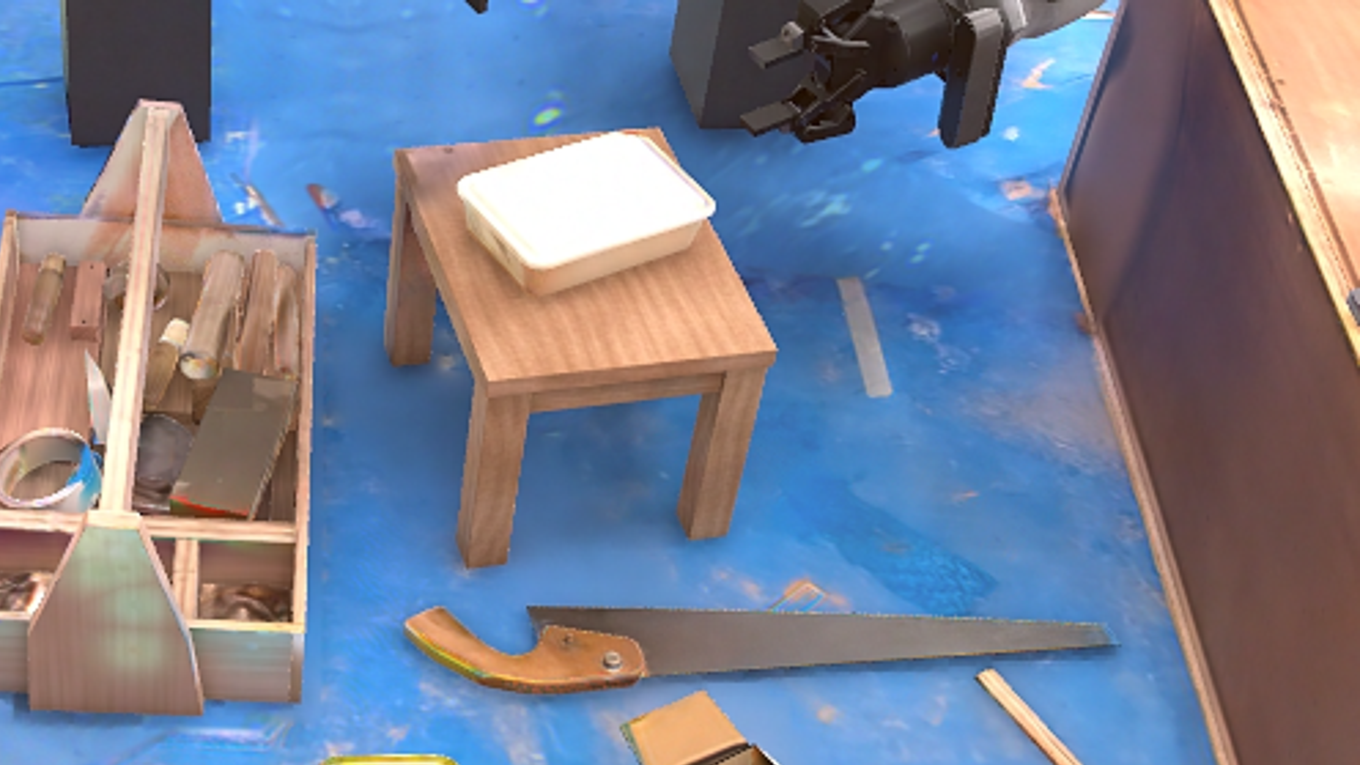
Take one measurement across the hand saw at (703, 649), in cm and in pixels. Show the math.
True span ≈ 52.1 cm
Opposite edges: (420, 649), (1072, 649)
Apparent span = 1072 − 420 = 652 px
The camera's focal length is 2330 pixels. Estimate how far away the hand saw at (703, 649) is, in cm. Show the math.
Distance = focal length × true span ÷ apparent span = 2330 × 52.1 ÷ 652 = 186.2 cm
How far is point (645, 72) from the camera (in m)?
2.367
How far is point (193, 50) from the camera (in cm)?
213.1
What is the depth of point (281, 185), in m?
2.182
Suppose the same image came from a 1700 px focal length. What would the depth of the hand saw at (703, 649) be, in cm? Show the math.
Distance = focal length × true span ÷ apparent span = 1700 × 52.1 ÷ 652 = 135.8 cm
